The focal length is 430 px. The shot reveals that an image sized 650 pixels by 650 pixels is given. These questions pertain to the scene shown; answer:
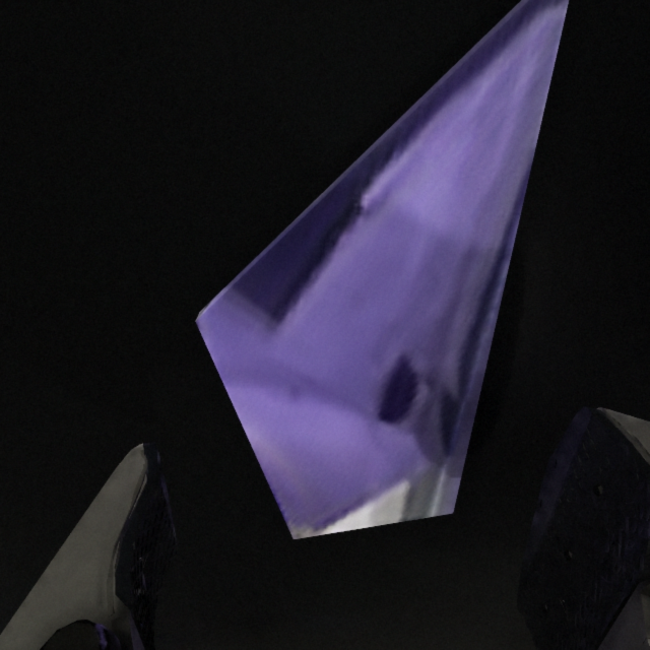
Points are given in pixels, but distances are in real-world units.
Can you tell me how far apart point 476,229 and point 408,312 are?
2.2cm

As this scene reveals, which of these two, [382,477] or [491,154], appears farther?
[382,477]

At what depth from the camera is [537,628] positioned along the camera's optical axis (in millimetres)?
94

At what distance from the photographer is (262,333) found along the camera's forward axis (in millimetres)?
96

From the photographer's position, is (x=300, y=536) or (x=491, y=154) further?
(x=300, y=536)

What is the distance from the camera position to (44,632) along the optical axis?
62 millimetres

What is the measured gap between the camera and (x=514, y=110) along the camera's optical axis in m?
0.075

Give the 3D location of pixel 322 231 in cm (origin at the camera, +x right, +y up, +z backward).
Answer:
(-0.1, 1.8, -8.5)

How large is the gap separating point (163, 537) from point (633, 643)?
0.256 feet

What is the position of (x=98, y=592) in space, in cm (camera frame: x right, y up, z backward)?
(-3.4, -4.1, -6.6)

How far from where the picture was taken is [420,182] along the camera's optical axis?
0.081m

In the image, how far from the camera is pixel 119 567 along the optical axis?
70 millimetres

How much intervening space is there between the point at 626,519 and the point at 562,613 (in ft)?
0.111

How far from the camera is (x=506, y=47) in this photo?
2.77 inches

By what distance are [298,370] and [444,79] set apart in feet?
0.213

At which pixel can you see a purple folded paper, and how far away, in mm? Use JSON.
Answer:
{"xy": [421, 222], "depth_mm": 85}

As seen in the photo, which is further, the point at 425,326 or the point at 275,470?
the point at 275,470

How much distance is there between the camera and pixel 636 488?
64mm
